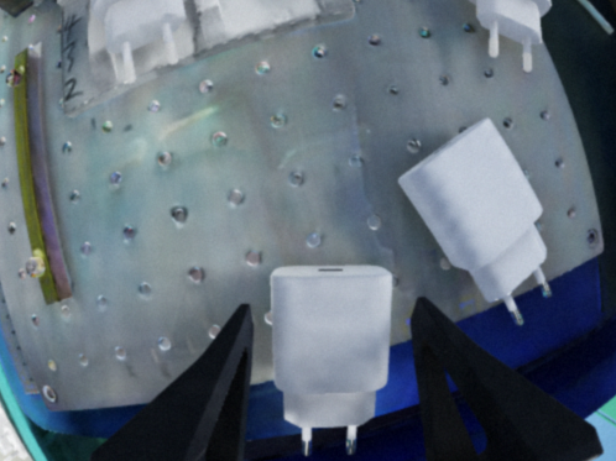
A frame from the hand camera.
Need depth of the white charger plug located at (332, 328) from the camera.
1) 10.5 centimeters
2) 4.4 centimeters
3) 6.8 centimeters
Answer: 1
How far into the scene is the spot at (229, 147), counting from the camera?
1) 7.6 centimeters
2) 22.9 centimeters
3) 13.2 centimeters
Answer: 3
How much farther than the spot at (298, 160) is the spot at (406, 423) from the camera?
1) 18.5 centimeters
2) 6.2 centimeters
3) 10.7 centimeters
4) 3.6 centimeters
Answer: 3
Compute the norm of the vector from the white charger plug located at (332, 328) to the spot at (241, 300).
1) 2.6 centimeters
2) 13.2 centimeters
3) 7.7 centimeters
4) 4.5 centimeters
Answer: 4
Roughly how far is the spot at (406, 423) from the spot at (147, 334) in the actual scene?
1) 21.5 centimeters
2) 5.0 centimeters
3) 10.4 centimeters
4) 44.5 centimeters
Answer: 1
